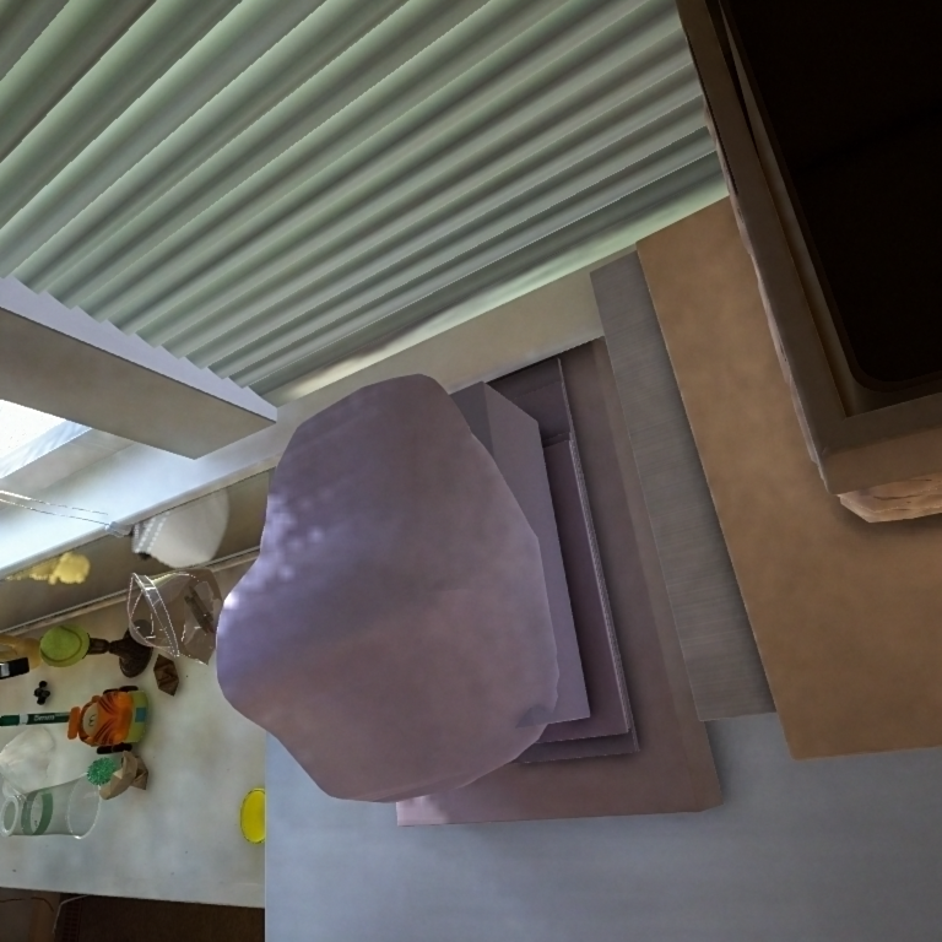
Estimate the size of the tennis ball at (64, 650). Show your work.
Physical size ≈ 6.2 cm
Edges: (64, 624), (64, 666)
Apparent size = 666 - 624 = 42 px
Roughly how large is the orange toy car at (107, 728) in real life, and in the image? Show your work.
Physical size ≈ 10.3 cm
Edges: (107, 689), (107, 754)
Apparent size = 754 - 689 = 65 px
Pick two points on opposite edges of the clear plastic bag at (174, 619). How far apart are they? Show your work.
Physical size ≈ 12.9 cm
Edges: (174, 570), (174, 658)
Apparent size = 658 - 570 = 88 px
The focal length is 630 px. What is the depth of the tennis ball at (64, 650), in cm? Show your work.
Distance = focal length * physical size / apparent size = 630 * 6.2 / 42 = 93.0 cm
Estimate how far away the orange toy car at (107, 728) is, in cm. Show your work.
Distance = focal length * physical size / apparent size = 630 * 10.3 / 65 = 99.8 cm
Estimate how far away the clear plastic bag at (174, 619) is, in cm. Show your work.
Distance = focal length * physical size / apparent size = 630 * 12.9 / 88 = 92.4 cm
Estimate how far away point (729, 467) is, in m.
0.270
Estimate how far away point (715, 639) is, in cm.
26.4
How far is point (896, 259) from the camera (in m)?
0.250
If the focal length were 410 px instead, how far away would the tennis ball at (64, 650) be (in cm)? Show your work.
Distance = focal length * physical size / apparent size = 410 * 6.2 / 42 = 60.5 cm
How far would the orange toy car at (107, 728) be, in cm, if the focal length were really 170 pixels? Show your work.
Distance = focal length * physical size / apparent size = 170 * 10.3 / 65 = 26.9 cm
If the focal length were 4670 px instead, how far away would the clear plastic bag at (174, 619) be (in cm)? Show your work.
Distance = focal length * physical size / apparent size = 4670 * 12.9 / 88 = 684.6 cm
